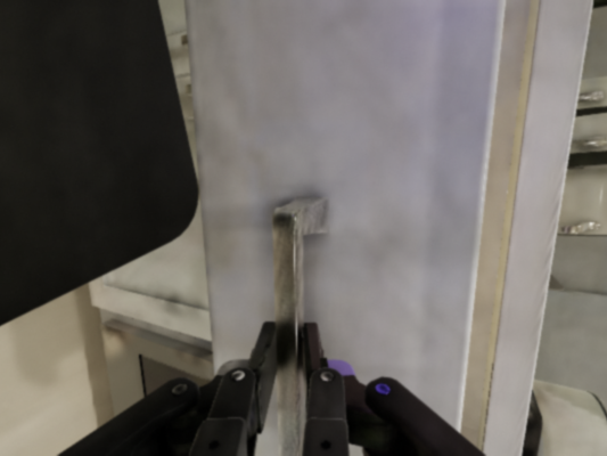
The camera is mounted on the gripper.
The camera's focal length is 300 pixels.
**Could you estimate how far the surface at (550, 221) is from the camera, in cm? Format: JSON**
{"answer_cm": 27.1}

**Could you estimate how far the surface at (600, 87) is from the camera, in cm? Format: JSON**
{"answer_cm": 51.0}

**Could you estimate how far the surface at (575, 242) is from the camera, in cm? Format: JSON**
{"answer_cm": 77.6}

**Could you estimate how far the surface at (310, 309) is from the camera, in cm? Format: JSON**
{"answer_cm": 16.9}

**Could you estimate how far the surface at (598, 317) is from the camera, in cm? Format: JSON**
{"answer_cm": 76.7}

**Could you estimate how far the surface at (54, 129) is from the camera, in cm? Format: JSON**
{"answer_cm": 8.7}

